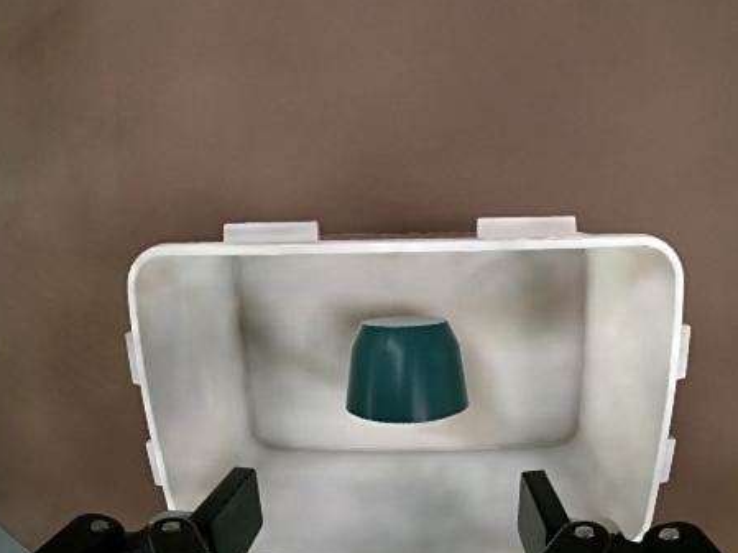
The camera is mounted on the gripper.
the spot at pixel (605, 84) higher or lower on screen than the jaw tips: higher
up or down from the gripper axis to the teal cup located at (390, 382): up
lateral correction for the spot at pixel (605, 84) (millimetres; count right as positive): +115
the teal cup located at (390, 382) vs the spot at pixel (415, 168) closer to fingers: teal cup located at (390, 382)
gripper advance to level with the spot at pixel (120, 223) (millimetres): 132
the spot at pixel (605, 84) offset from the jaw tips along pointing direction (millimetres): 124
